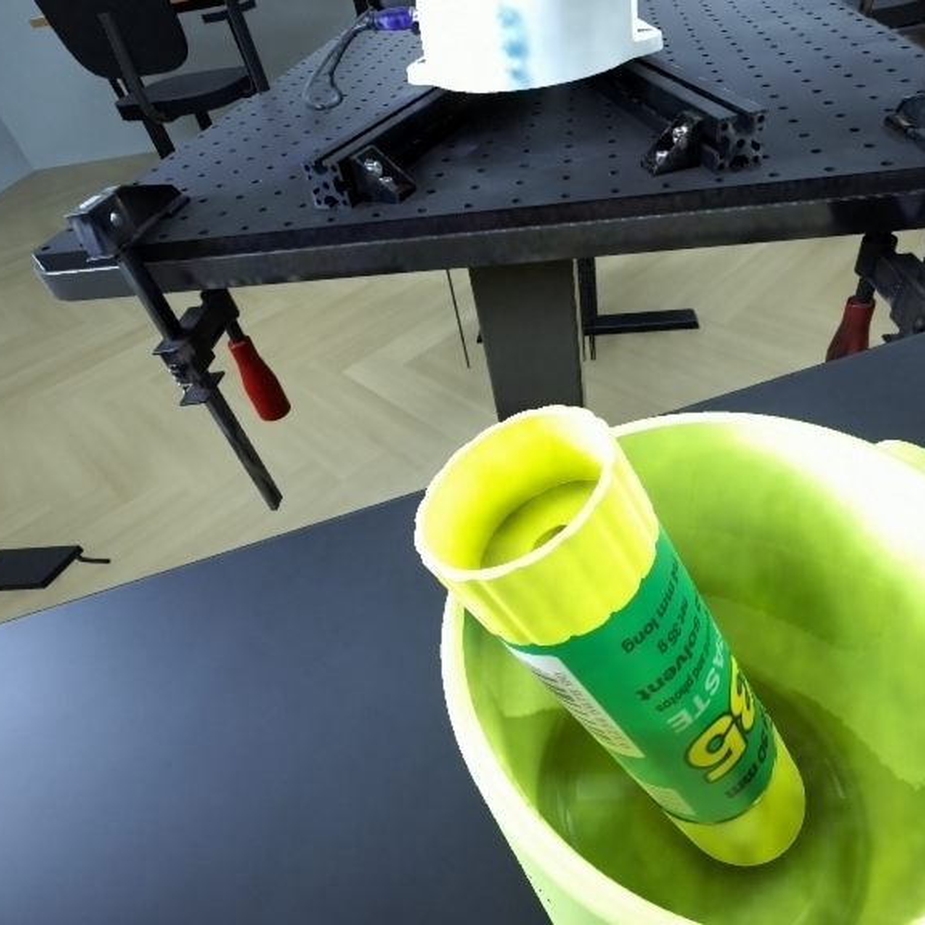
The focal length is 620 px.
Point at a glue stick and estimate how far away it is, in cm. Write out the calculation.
Location: (508, 521)
Opposite edges: (545, 685), (678, 557)
Size in the image = √((678 − 545)² + (685 − 557)²) = 185 px
Real size ≈ 2.7 cm
Depth = focal length × real size / size in the image = 620 × 2.7 / 185 = 9.0 cm
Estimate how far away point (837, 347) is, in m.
0.478
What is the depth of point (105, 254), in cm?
38.4
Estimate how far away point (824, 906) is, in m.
0.134
